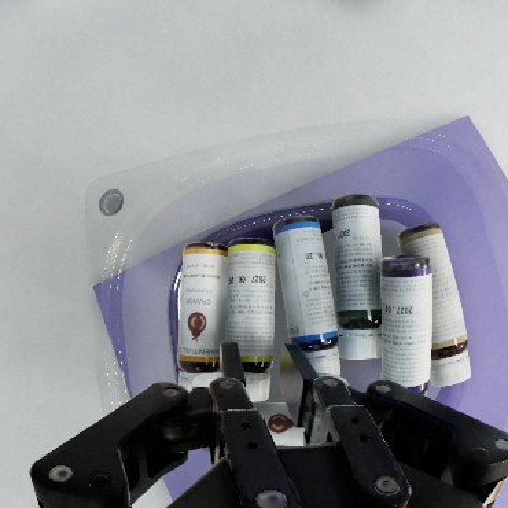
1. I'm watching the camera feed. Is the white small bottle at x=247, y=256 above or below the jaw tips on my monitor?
above
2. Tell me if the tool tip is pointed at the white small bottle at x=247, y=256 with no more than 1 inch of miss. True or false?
false
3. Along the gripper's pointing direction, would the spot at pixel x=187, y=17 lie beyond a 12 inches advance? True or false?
false
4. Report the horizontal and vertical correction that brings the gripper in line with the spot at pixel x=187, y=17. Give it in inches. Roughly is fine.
left: 1 inch, up: 9 inches
